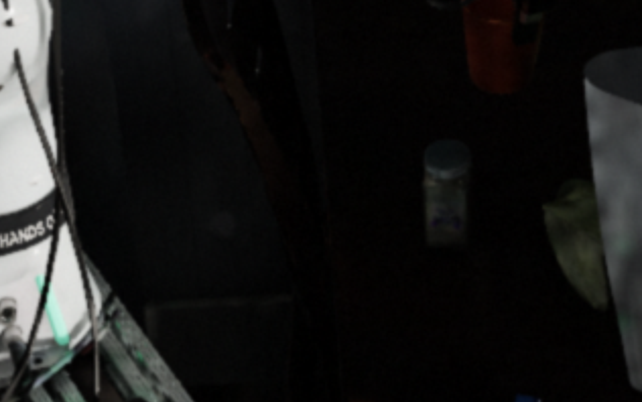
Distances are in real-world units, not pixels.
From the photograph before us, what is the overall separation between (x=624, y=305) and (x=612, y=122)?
0.166 m

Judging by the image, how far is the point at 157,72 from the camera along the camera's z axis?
7.240ft

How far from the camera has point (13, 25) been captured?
1135 mm

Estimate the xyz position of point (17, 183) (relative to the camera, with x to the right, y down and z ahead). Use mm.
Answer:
(-236, -13, 1289)

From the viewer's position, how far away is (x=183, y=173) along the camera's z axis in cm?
230.6

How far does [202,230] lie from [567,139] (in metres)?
0.803

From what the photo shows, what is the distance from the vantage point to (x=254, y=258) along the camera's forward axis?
2401 mm

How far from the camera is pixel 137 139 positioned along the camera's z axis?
7.443ft

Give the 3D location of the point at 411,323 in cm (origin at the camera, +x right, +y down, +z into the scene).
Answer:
(8.1, 11.0, 147.1)

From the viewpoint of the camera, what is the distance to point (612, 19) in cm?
188.0

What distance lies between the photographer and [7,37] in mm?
1133

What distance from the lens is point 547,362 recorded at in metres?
1.422
